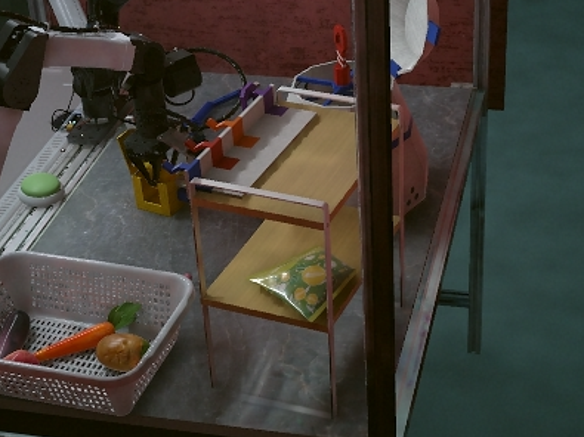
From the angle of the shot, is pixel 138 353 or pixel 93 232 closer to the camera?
pixel 138 353

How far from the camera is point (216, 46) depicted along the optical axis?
2748 mm

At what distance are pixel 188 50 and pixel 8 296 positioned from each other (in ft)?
1.773

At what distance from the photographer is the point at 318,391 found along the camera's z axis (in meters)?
1.797

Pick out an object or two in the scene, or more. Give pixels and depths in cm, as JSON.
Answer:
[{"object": "hook rack", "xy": [241, 160], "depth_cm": 171.1}, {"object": "white plastic basket", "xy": [123, 393], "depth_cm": 173.0}, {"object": "green round button", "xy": [33, 189], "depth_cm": 227.9}, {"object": "orange carrot", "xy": [116, 324], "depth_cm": 192.2}]

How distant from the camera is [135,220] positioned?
2.229 metres

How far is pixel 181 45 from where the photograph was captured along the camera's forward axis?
276.9 centimetres

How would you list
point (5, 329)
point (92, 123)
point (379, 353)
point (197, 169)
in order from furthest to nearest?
point (92, 123), point (5, 329), point (197, 169), point (379, 353)

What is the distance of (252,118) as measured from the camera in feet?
5.865

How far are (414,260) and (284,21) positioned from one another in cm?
82.1

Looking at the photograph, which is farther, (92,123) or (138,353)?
(92,123)

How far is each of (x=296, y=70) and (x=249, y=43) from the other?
0.122 metres

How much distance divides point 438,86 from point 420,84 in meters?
0.040

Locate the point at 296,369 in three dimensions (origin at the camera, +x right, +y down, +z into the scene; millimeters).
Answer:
(7, 232, 1844)

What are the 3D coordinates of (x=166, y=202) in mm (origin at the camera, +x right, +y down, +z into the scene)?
(-229, -28, 2215)

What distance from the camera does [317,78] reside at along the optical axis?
2.141 meters

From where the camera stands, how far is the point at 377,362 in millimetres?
1527

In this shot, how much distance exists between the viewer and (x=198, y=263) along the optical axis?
5.595ft
